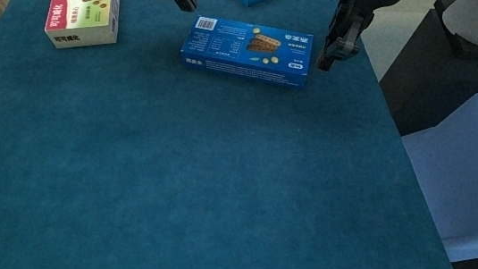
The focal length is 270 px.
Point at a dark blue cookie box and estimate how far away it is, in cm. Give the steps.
Pixel: (277, 67)
Endpoints: (185, 39), (309, 62)
Size in the image = sqrt((309 - 185)^2 + (62 - 39)^2) = 126 px
True size: about 21.1 cm
Depth = focal length * true size / size in the image = 270 * 21.1 / 126 = 45.2 cm
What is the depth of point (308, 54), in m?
0.460
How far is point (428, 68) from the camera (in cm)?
58.8
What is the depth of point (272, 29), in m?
0.487
